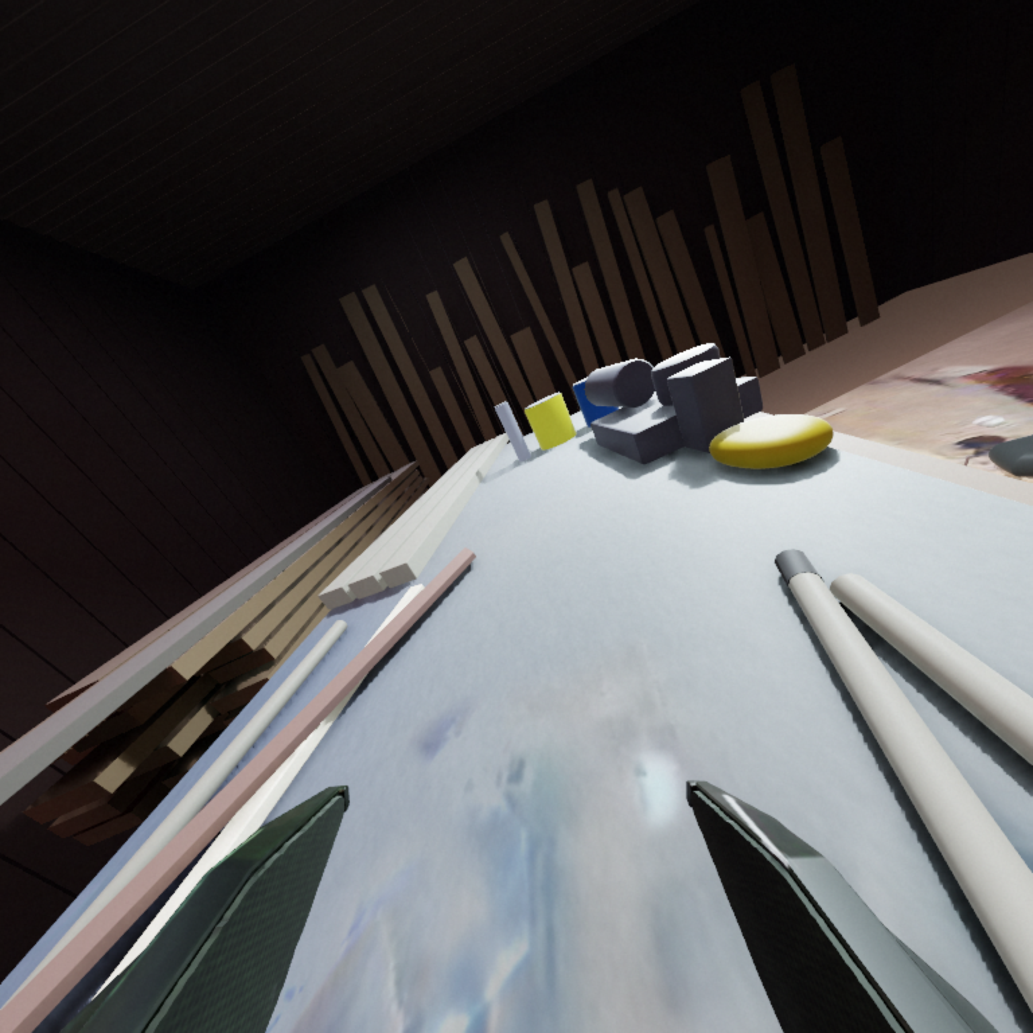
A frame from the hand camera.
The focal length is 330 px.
The yellow can at (546, 423) has a width of 3.9 inches.
When the pale dowel at (996, 887) and the yellow can at (546, 423) are compared by distance to the camera, the closer is the pale dowel.
In the comparison between the dusty-pink strip at (65, 973) and the yellow flattened ellipsoid at (759, 437), the closer to the camera is the dusty-pink strip.
